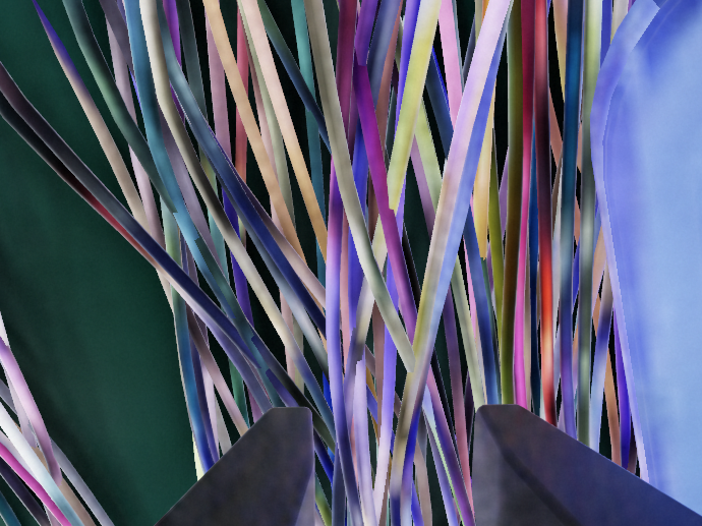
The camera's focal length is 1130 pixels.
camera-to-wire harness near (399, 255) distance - 10.1 cm
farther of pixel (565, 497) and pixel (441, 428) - pixel (441, 428)
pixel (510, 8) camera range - 8.2 cm
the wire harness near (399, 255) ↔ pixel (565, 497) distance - 2.7 cm
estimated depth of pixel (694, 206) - 10.6 cm
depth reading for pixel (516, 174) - 11.5 cm
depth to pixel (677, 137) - 10.1 cm
